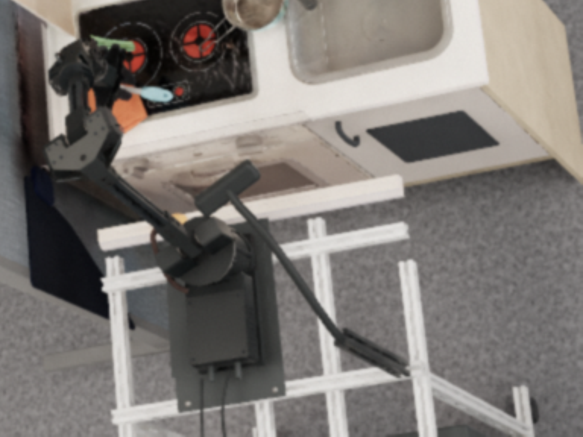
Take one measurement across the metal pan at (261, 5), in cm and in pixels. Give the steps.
Physical span ~ 8.5 cm
Edge pixels: (221, 3), (273, 26)
Span in the image = sqrt((273 - 221)**2 + (26 - 3)**2) = 57 px
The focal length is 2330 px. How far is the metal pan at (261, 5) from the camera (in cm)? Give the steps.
Depth = focal length * physical span / span in the image = 2330 * 8.5 / 57 = 347.5 cm
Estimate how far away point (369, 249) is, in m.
3.906
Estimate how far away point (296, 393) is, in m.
3.206
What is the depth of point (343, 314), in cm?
389.4
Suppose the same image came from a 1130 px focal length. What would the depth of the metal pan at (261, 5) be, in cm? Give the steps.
Depth = focal length * physical span / span in the image = 1130 * 8.5 / 57 = 168.5 cm
